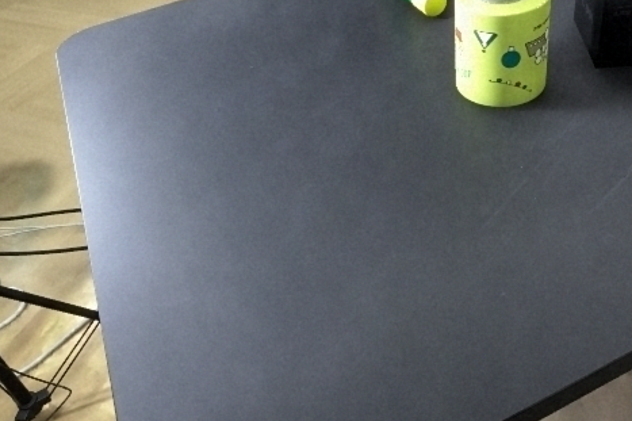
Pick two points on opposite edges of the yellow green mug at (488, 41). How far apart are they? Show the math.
Actual size ≈ 8.1 cm
Edge pixels: (456, 41), (547, 41)
Apparent size = 547 - 456 = 91 px
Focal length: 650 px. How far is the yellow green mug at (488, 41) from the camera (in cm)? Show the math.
Distance = focal length * actual size / apparent size = 650 * 8.1 / 91 = 57.9 cm
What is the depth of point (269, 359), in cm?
42.2
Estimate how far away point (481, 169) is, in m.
0.538
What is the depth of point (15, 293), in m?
1.063
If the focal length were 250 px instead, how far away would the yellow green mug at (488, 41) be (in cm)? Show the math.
Distance = focal length * actual size / apparent size = 250 * 8.1 / 91 = 22.3 cm
